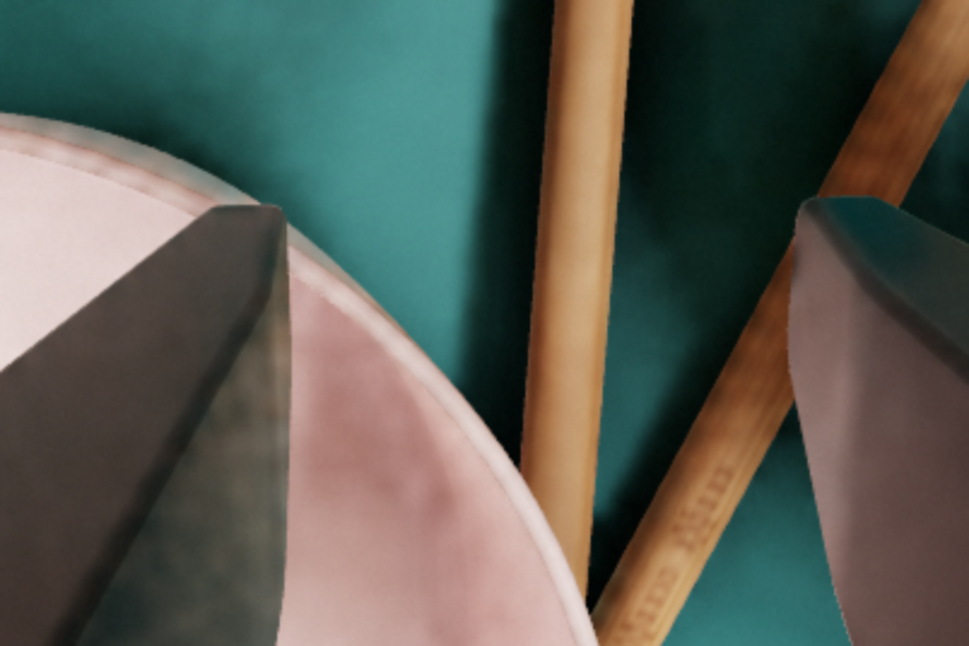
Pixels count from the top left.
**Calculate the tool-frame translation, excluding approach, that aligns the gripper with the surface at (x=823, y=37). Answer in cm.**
3.4 centimetres to the right, 1.8 centimetres down

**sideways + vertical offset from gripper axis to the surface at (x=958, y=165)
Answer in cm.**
4.8 centimetres to the right, 3.1 centimetres down

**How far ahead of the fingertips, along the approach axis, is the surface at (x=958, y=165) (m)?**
0.079 metres

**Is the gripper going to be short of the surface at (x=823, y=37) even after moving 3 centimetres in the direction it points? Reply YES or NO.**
YES

